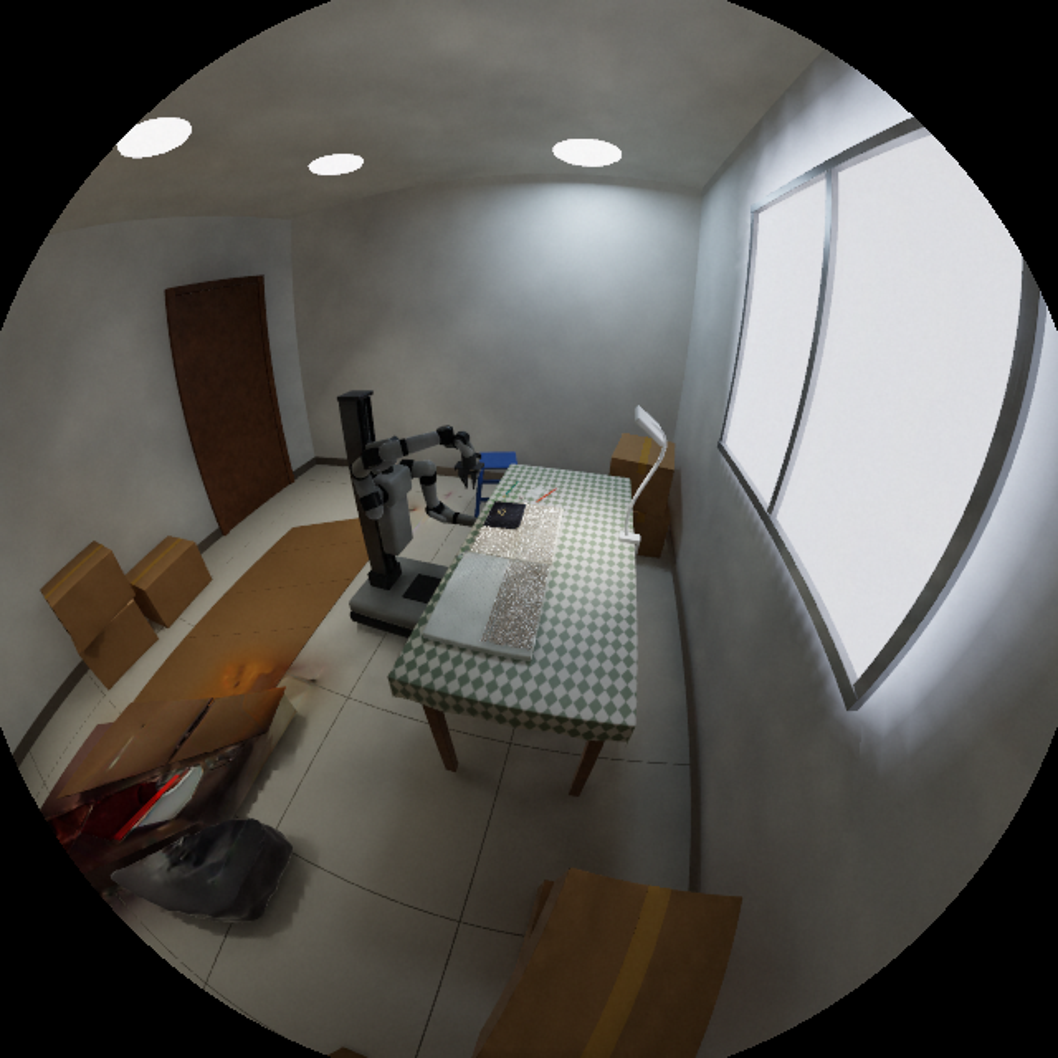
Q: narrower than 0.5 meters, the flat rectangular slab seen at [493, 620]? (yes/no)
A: Yes.
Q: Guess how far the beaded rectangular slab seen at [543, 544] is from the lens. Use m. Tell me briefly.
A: Somewhere near 1.436 meters.
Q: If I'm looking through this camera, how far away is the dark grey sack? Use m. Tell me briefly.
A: That's 0.700 meters.
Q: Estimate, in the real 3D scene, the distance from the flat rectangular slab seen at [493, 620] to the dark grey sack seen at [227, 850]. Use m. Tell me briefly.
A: Best guess: 1.303 meters.
